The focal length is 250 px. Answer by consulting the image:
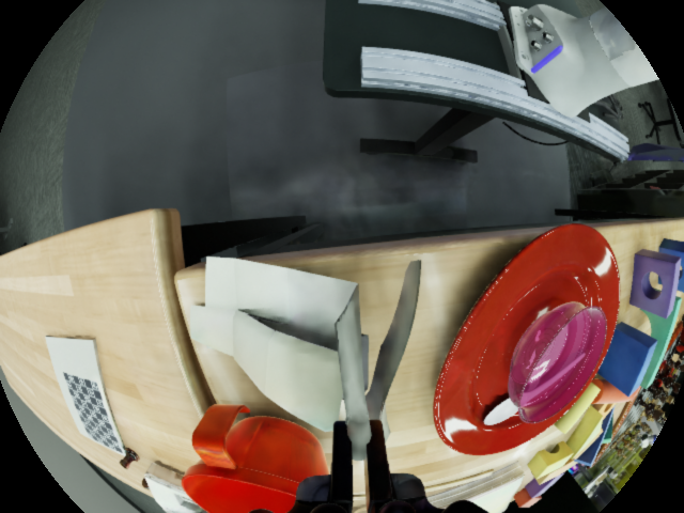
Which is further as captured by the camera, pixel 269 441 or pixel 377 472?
pixel 269 441

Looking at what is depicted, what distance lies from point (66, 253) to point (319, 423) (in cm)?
32.8

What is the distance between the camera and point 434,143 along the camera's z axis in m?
0.806

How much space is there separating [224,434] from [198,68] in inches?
64.55

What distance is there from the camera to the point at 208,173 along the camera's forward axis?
1091mm

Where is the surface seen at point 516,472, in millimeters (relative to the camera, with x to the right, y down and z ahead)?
(258, 319, 204)

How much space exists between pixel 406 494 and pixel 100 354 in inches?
13.49

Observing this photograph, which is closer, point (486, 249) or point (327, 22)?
point (486, 249)

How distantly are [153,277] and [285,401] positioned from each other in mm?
150

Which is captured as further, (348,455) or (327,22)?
(327,22)

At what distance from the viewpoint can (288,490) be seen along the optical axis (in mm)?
105

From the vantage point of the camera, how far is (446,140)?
0.752 m

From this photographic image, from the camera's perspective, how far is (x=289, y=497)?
169 mm

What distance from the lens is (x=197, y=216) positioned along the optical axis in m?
1.126

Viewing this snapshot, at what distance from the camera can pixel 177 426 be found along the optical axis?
20.1 centimetres

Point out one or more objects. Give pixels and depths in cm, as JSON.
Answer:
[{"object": "yellow cylinder block", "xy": [589, 393], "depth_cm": 16.9}, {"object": "white napkin", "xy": [257, 310], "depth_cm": 16.3}, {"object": "wooden chopstick", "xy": [450, 483], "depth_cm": 21.6}, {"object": "pink clear bowl", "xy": [561, 370], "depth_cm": 17.3}]

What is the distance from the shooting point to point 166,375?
18.7cm

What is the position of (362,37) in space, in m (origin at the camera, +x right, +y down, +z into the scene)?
(0.029, -0.305, 0.255)
